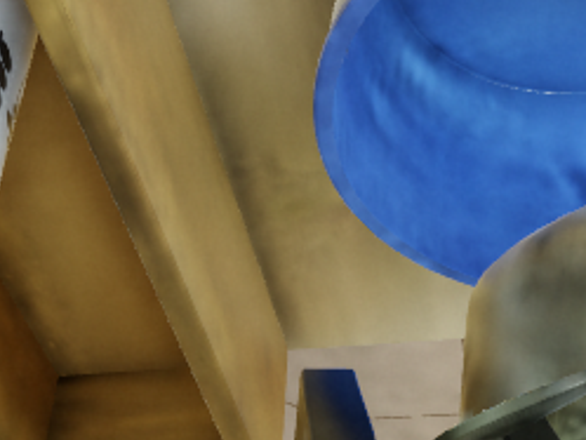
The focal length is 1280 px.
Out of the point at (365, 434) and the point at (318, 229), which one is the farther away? the point at (318, 229)
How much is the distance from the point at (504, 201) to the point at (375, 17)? 4.8 cm
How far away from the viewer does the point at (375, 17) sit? 26.2 cm
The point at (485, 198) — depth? 27.4 cm
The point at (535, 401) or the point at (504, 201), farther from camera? the point at (504, 201)
